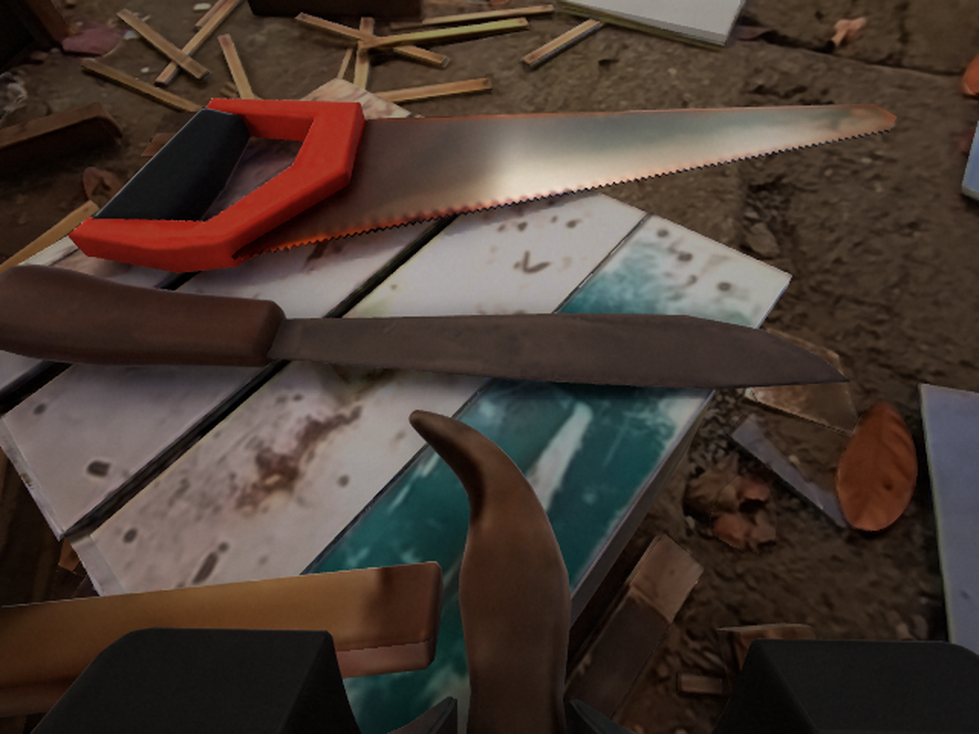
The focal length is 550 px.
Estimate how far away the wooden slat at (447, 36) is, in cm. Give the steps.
Actual span ≈ 27.7 cm
Endpoints: (359, 48), (528, 25)
Span in the image = √((528 - 359)² + (48 - 25)²) = 171 px
Distance from the camera = focal length × actual span / span in the image = 550 × 27.7 / 171 = 89.1 cm
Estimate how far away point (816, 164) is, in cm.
75.2
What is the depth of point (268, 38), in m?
0.92
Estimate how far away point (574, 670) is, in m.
0.45
